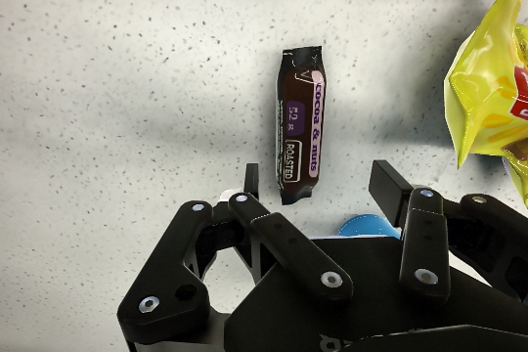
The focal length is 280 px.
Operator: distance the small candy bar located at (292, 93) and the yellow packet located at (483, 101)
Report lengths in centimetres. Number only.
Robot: 11.7
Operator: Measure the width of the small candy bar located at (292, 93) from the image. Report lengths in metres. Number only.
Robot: 0.035
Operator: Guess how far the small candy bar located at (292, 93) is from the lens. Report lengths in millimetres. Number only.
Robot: 207
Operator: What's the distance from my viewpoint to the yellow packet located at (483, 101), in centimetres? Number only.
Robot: 17.1
